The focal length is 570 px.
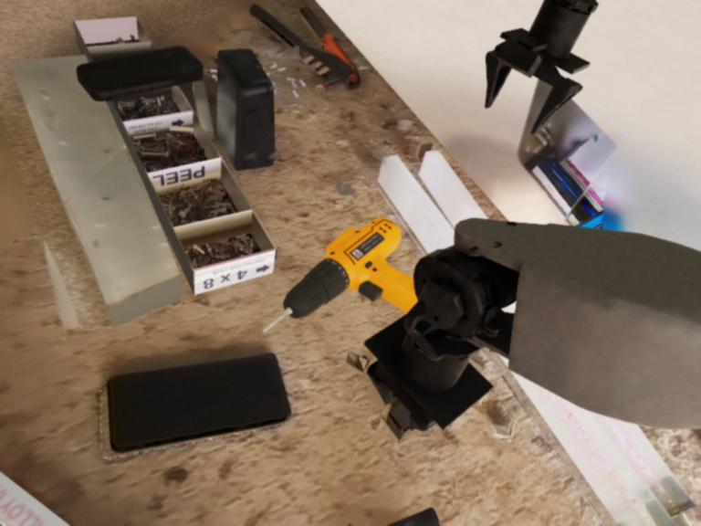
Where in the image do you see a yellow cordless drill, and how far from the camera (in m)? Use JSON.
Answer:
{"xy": [367, 252], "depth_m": 0.687}

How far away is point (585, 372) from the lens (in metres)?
0.356

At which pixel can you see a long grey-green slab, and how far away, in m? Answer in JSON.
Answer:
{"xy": [63, 111], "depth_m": 0.766}

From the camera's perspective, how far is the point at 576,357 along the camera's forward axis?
355mm

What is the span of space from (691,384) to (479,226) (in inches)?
6.21

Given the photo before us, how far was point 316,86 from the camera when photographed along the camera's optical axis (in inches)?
38.14

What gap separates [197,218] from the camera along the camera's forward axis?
0.731 meters

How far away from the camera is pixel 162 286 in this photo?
2.009 feet

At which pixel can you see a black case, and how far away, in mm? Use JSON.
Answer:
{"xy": [244, 138], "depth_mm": 766}

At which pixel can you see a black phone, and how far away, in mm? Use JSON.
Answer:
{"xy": [136, 419], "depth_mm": 538}

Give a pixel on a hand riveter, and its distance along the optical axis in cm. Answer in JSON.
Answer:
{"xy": [317, 58], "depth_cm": 101.5}

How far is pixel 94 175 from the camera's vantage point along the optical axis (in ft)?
2.277

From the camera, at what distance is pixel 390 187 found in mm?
820

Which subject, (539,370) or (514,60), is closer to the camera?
(539,370)

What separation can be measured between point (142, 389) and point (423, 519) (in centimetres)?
28.9

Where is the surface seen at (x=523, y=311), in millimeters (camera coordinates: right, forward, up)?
(111, 369, -31)

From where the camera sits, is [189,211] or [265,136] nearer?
[189,211]

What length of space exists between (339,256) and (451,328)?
27.4 centimetres

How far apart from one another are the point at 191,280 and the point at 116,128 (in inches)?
10.08

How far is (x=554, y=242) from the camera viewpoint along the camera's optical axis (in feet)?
1.235

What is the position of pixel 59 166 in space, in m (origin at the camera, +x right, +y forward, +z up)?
(-0.354, 0.698, 0.117)

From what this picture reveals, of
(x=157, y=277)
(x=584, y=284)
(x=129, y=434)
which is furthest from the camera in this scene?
(x=157, y=277)
